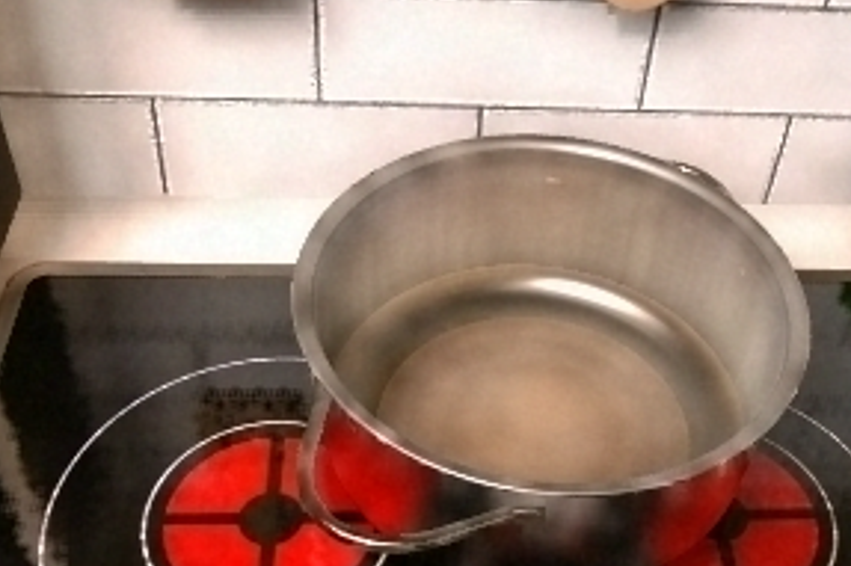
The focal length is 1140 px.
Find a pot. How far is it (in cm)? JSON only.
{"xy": [603, 306], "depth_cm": 33.8}
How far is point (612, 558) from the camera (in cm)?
25.5
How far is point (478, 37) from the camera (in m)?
0.336
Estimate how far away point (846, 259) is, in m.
0.371
